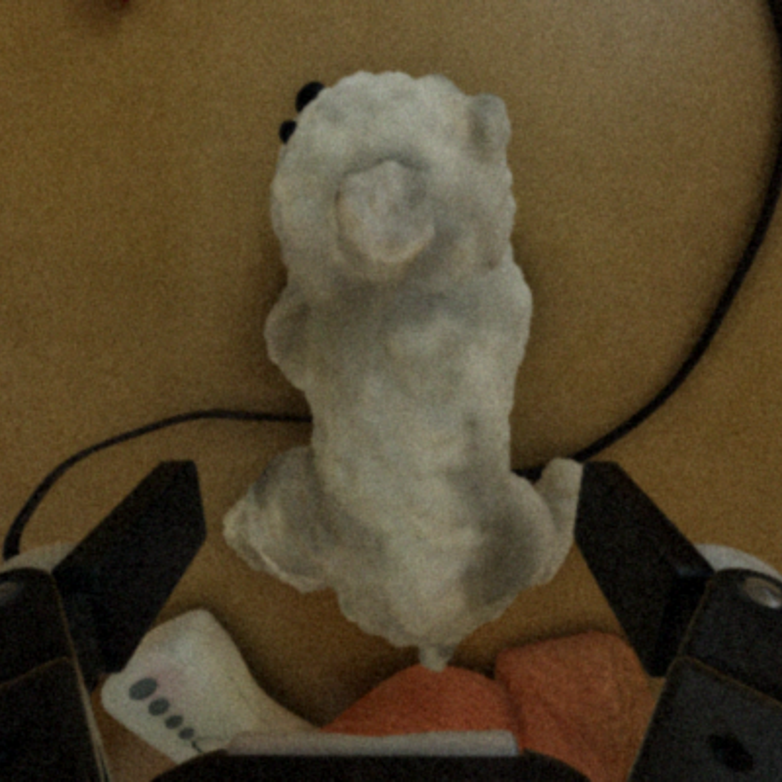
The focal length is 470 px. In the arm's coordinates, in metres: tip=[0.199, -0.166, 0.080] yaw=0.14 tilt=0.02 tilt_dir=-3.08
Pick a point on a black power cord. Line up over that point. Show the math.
Black power cord: at (779, 14)
Going straight down, the gripper lands at: (397, 392)
Error right in the image ≈ 0.121 m
Error up in the image ≈ 0.122 m
Image right, in the arm's axes = (cos(yaw), sin(yaw)) = (cos(0.14), sin(0.14)) = (0.990, 0.140)
Image up, in the arm's axes = (-sin(yaw), cos(yaw)) = (-0.140, 0.990)
Move = error right × image right + error up × image up = 0.121 × (0.990, 0.140) + 0.122 × (-0.140, 0.990) = (0.103, 0.138) m
Target = tip + move = (0.199, -0.166) + (0.103, 0.138) = (0.302, -0.028) m
Length of the move = √(0.103² + 0.138²) = 0.172 m
Lined up before the move (within 0.02 m)? 0.172 ≥ 0.02, so no
